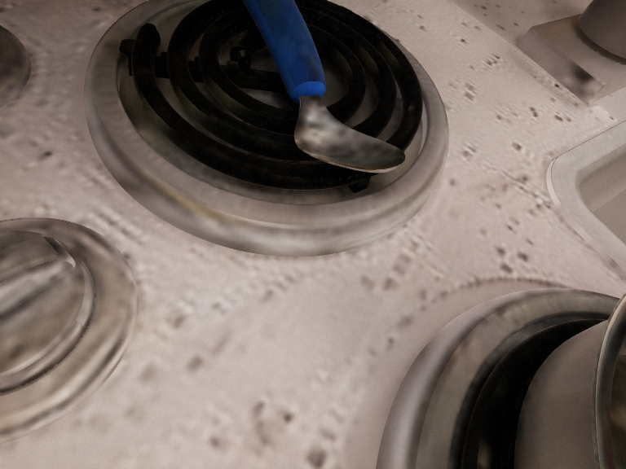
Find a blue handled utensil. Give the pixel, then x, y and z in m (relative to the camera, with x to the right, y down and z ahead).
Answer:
(315, 120), at (0.001, -0.035, 0.117)

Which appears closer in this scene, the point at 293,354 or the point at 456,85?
the point at 293,354

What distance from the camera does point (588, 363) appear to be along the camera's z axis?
7.2 centimetres

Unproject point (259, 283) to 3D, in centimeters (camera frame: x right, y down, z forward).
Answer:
(-1.5, 1.4, 11.0)

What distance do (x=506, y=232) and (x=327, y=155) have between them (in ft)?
0.25

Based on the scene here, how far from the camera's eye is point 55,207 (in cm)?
10.9

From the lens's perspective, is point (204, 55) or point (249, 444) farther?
point (204, 55)

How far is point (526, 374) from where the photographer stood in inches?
3.64

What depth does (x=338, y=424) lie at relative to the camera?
0.10 metres

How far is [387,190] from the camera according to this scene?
12.3 cm

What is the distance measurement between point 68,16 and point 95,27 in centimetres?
1.2

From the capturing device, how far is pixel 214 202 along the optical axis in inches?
4.22

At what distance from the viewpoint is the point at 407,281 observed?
121mm

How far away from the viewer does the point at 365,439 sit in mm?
95

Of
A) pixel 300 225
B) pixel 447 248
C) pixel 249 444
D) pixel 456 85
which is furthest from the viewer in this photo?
pixel 456 85

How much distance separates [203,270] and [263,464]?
0.05 meters

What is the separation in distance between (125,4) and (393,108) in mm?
124

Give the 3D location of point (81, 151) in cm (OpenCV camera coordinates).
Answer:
(-7.3, -2.6, 12.1)
